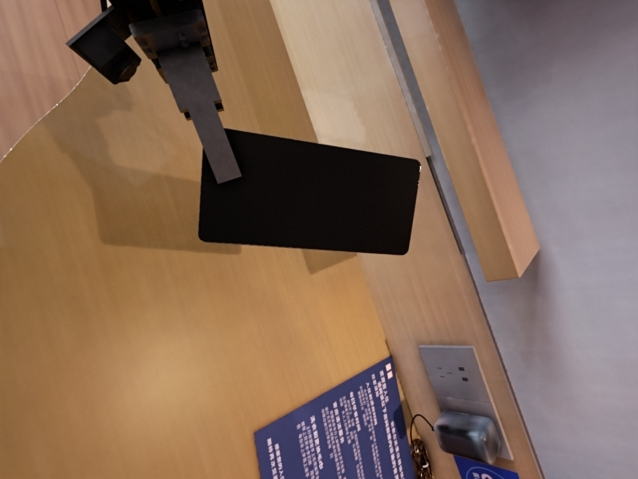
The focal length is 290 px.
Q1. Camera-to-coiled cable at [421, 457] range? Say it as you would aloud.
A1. Fifty centimetres

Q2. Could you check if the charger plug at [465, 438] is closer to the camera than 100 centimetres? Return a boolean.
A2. True

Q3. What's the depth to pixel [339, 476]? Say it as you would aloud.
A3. Thirty-nine centimetres

